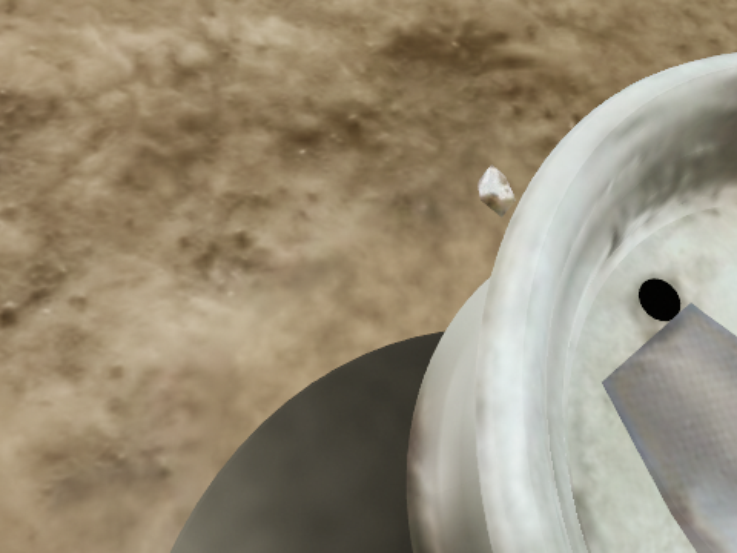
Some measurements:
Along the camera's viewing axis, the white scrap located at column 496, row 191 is 52.4 cm out.
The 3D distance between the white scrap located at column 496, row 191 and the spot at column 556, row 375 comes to 39.9 cm.
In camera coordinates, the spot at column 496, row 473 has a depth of 11.4 cm.
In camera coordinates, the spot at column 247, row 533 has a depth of 19.3 cm.
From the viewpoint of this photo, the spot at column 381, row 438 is 20.9 cm away.
